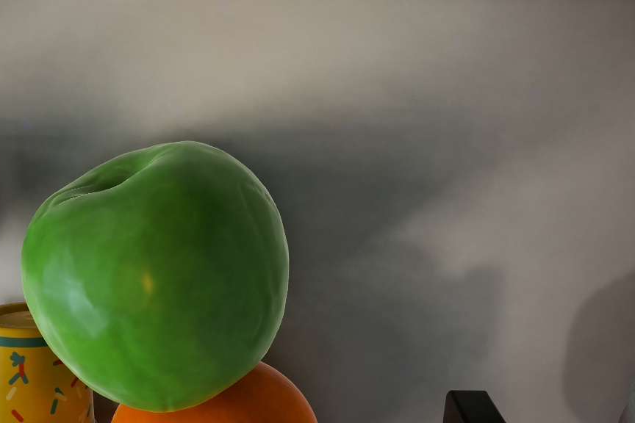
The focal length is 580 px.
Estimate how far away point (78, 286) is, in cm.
14.3
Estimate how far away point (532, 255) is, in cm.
21.8
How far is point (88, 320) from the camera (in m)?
0.144
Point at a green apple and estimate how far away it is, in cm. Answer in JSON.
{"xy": [183, 304], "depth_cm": 14.3}
